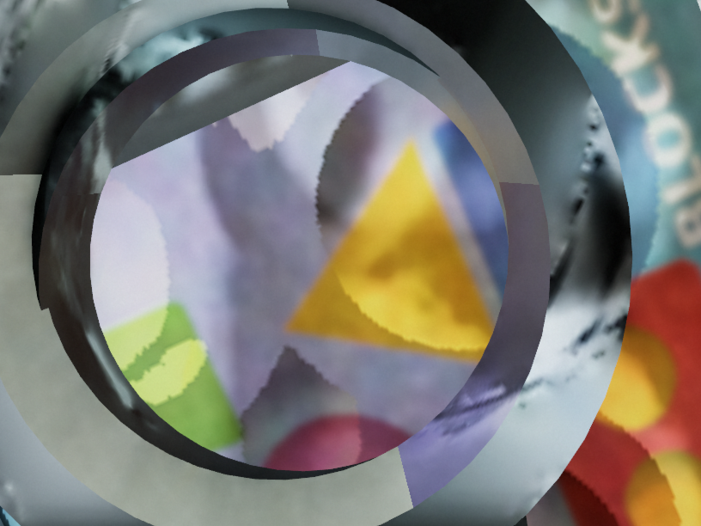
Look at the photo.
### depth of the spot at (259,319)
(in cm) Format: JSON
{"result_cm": 15.5}

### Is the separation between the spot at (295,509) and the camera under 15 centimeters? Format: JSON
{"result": true}

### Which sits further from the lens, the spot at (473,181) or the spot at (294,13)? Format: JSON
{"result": "spot at (473,181)"}

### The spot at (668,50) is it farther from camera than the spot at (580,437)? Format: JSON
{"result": true}

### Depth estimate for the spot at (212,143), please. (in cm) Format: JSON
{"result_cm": 15.0}

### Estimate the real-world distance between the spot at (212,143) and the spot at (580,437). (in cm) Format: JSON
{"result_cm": 8.6}

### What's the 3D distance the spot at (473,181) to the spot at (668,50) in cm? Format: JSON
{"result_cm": 3.4}

